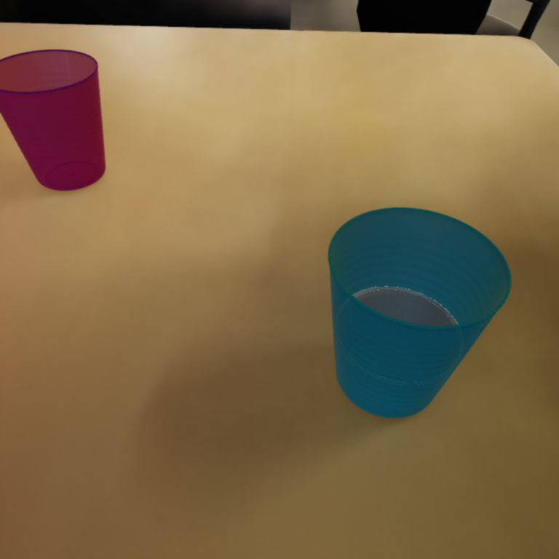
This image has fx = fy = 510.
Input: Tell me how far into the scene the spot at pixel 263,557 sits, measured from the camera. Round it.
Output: Roughly 0.20 meters.
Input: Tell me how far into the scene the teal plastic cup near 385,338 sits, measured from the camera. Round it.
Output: Roughly 0.20 meters.
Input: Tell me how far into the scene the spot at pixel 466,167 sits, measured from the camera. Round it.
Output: Roughly 0.43 meters.
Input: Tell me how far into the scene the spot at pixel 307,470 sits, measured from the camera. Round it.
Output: Roughly 0.23 meters.
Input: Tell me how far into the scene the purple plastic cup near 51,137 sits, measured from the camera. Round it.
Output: Roughly 0.35 meters.
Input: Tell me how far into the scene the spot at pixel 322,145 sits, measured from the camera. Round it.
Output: Roughly 0.45 meters.
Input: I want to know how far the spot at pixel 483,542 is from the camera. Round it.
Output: Roughly 0.21 meters.
